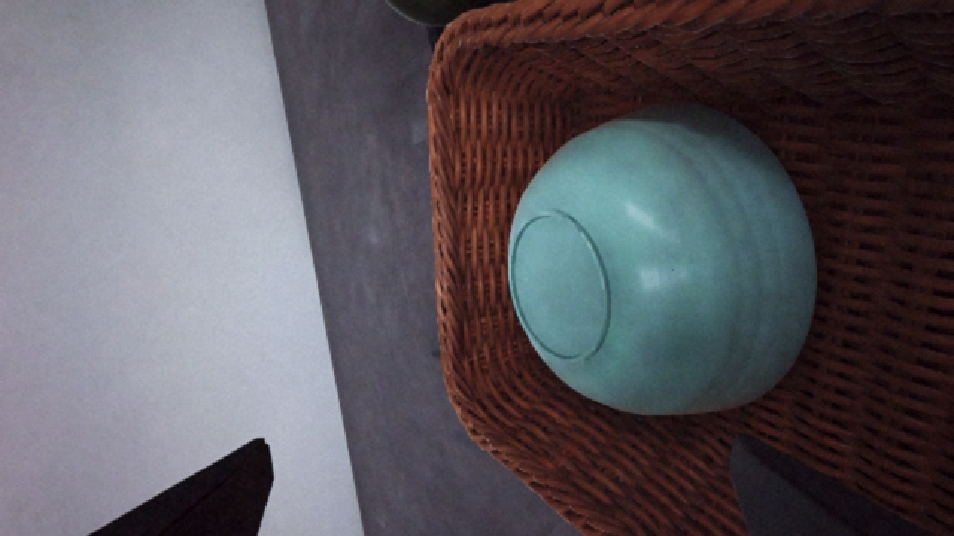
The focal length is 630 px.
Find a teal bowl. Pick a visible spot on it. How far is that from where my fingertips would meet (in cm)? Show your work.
Where the fingertips would meet: at (499, 465), depth ≈ 12.6 cm
Teal bowl: at (613, 274), depth ≈ 19.6 cm
Ahead = object depth − fingertip depth = 19.6 − 12.6 = 7.0 cm
Right of the fingertips ≈ 3.8 cm
Down from the fingertips ≈ -3.7 cm
Total distance = √(ahead² + right² + down²) = √(7.0² + 3.8² + (-3.7)²) = 8.8 cm
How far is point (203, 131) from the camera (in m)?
0.651
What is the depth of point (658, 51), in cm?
19.8
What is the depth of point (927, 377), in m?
0.177
